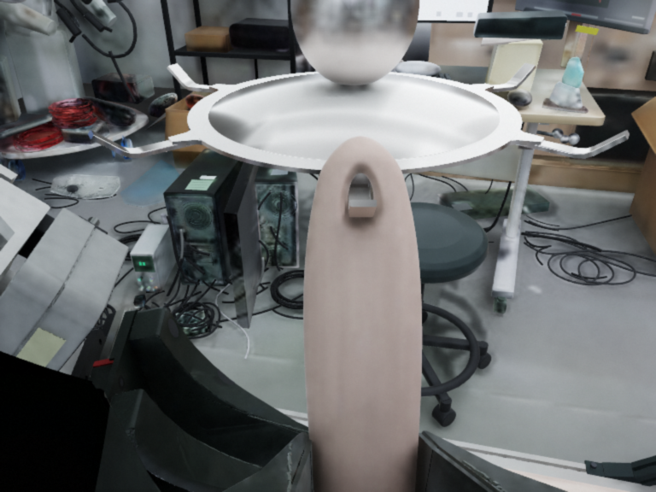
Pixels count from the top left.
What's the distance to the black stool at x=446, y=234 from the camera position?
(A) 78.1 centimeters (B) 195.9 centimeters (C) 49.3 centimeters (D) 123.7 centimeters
D
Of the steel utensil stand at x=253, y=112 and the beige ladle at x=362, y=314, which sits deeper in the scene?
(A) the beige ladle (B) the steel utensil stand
B
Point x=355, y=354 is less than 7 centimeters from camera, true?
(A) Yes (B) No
B
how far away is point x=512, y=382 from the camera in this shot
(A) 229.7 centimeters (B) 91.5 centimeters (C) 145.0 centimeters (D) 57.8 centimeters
C
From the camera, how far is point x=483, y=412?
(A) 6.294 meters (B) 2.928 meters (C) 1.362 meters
C
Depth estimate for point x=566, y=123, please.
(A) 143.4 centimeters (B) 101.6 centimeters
A
